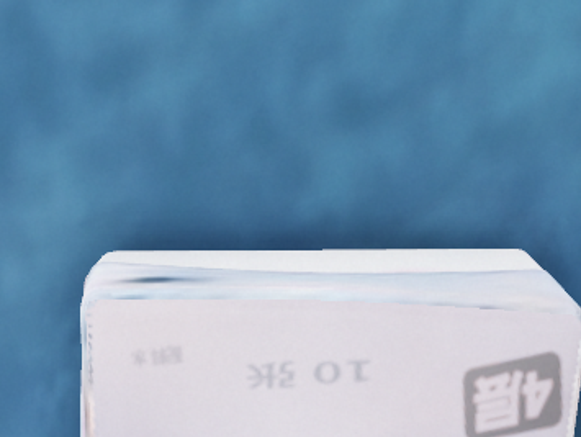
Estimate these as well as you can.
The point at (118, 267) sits 145 millimeters from the camera.
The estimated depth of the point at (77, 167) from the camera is 167 millimeters.
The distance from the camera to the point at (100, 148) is 166 millimeters.
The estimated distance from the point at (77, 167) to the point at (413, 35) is 47 millimeters.
